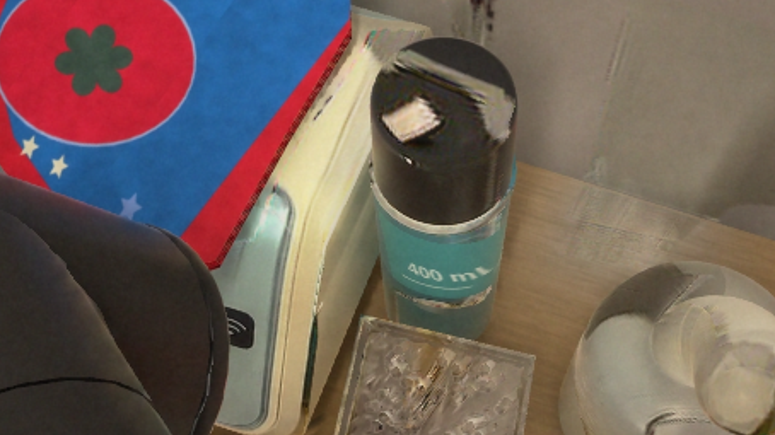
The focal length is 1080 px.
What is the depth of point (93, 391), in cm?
18.5
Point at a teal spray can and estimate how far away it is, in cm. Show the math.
Pixel: (437, 263)
Edge pixels: (379, 245), (503, 248)
Span in pixels = √((503 - 379)² + (248 - 245)²) = 124 px
Actual span ≈ 5.5 cm
Distance = focal length × actual span / span in pixels = 1080 × 5.5 / 124 = 47.9 cm
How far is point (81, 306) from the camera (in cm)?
20.9
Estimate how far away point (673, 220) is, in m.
0.595
